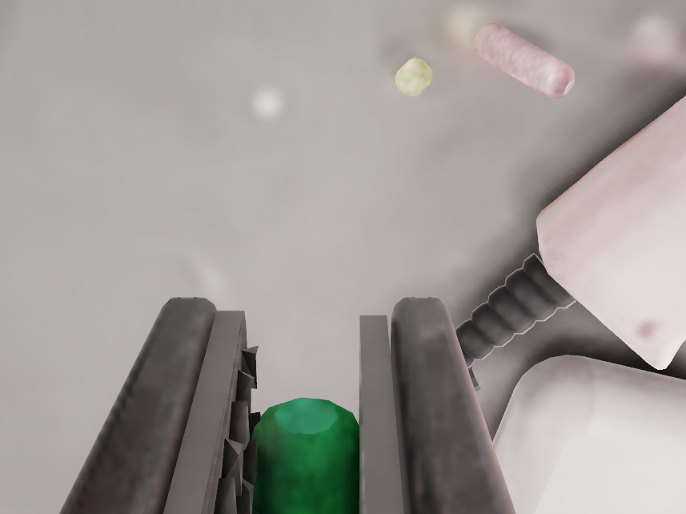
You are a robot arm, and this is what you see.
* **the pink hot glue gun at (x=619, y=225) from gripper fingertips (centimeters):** 7.8
